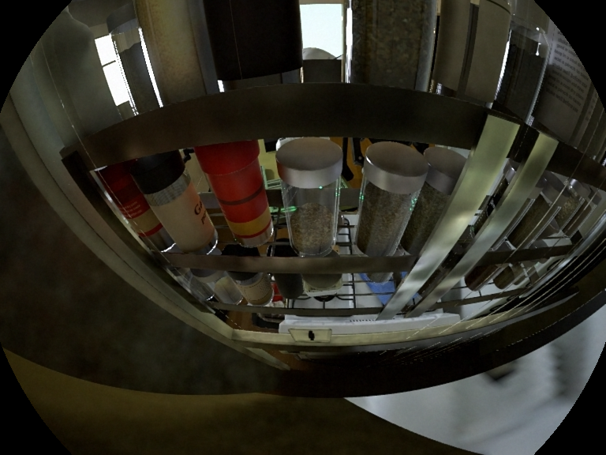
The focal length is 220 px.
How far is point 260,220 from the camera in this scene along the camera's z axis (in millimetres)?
182

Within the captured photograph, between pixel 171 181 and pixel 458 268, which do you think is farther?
pixel 458 268

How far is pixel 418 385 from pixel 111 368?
1.77 metres

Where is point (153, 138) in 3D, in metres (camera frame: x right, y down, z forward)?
(-0.078, -0.046, 0.092)

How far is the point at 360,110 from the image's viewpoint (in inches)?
3.22

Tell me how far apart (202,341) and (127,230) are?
1.212 ft

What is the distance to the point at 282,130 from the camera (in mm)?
92

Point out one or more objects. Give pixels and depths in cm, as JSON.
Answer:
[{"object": "herb jar", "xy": [301, 163], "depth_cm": 12.5}, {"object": "red spice bottle", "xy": [230, 164], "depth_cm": 13.1}]

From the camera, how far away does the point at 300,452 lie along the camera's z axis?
7.75 inches

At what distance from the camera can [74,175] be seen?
10.2 centimetres

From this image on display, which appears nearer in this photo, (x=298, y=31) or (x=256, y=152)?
(x=298, y=31)

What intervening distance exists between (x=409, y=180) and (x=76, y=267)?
0.31 metres

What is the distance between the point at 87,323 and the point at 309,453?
0.32 m

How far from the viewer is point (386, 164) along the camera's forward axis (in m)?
0.12

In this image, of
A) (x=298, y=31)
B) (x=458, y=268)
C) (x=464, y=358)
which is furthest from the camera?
(x=464, y=358)

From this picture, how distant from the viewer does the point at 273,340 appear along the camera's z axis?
0.45 metres

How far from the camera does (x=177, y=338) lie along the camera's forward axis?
1.073ft

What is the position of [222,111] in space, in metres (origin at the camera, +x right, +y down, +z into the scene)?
(-0.035, -0.050, 0.084)
